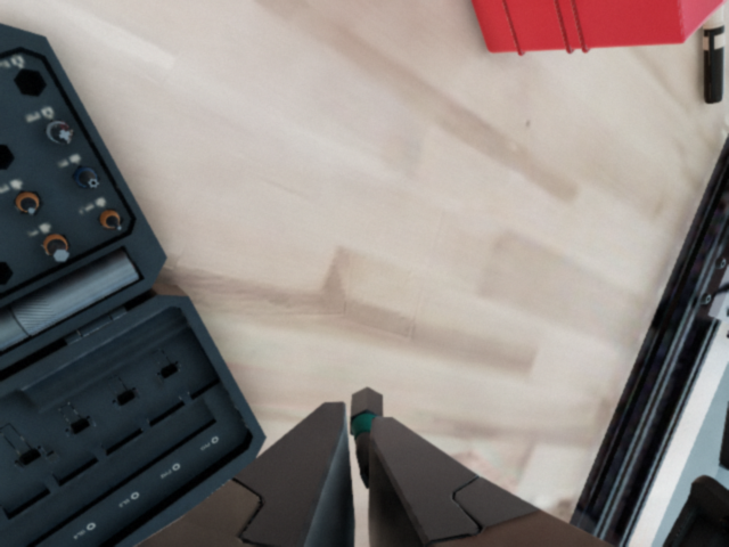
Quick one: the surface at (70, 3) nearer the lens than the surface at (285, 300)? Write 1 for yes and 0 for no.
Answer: 1
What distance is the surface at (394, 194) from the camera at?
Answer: 10.4 in.
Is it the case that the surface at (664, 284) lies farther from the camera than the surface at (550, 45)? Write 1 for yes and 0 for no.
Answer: 1
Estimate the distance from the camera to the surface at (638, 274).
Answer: Roughly 16.3 in.
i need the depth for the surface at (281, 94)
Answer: About 8.6 in from the camera.
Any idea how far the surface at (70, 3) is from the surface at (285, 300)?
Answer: The distance is about 5.3 in.
